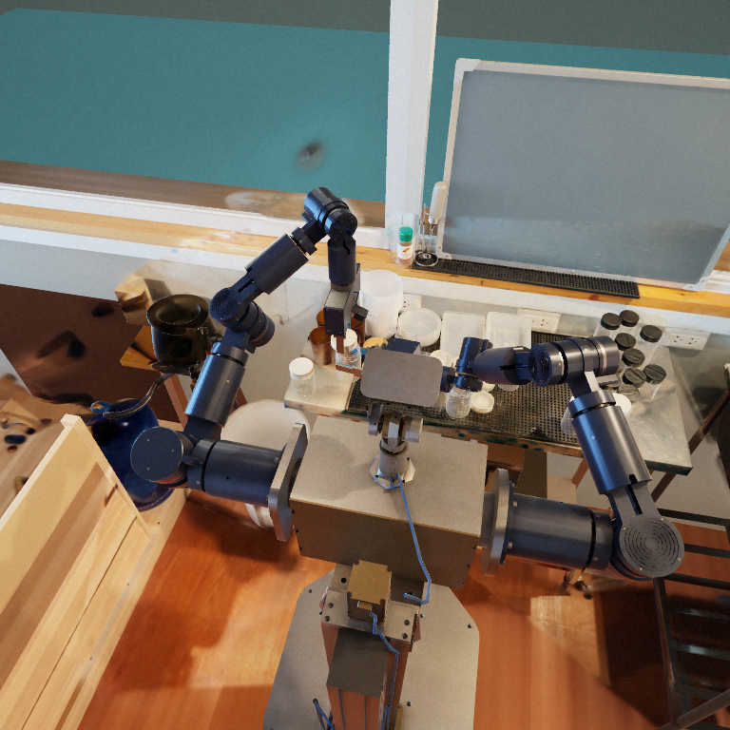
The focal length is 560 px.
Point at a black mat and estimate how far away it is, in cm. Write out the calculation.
Location: (562, 281)
Opposite edges: (413, 260), (639, 290)
Apparent size = sqrt((639 - 413)**2 + (290 - 260)**2) = 228 px
Actual size ~ 62.1 cm
Depth = focal length * actual size / apparent size = 560 * 62.1 / 228 = 152.5 cm
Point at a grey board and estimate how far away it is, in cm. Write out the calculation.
Location: (511, 191)
Opposite edges: (578, 274), (601, 69)
Apparent size = sqrt((601 - 578)**2 + (274 - 69)**2) = 206 px
Actual size ~ 52.0 cm
Depth = focal length * actual size / apparent size = 560 * 52.0 / 206 = 141.4 cm
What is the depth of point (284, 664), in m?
1.549
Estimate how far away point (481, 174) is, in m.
1.424
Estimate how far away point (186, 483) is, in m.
1.009
